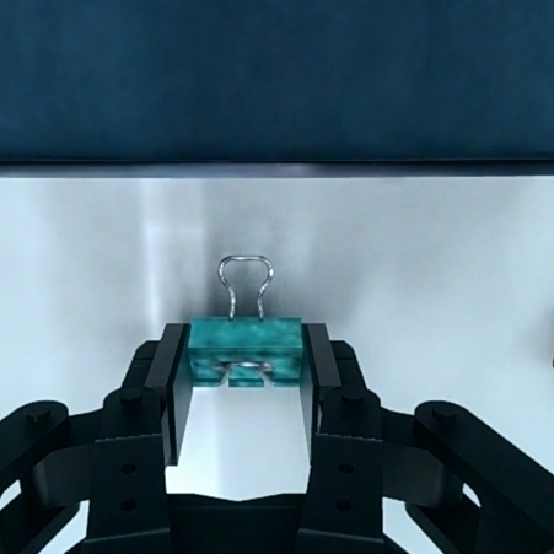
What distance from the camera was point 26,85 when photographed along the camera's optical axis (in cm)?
16.8

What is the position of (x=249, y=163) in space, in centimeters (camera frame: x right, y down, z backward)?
(-0.8, -3.2, -17.3)

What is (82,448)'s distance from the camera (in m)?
0.12

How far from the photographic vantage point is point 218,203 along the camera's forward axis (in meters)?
0.18

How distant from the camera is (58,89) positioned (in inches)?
6.64

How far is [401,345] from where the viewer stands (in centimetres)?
19.5

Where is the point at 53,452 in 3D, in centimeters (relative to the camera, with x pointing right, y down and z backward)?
(-4.5, 3.5, -12.3)

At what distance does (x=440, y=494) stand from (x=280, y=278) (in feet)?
0.26

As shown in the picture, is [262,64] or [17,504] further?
[262,64]

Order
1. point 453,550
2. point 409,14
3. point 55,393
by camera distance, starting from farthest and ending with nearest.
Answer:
point 55,393
point 409,14
point 453,550

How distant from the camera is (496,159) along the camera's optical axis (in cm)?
17.9

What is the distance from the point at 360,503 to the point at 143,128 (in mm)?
120

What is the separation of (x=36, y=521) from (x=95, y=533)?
0.144 feet

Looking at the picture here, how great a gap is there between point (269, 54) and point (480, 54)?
58mm

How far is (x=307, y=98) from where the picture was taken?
0.17 metres

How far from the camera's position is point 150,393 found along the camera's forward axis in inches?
5.27

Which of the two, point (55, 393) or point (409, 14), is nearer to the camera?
point (409, 14)
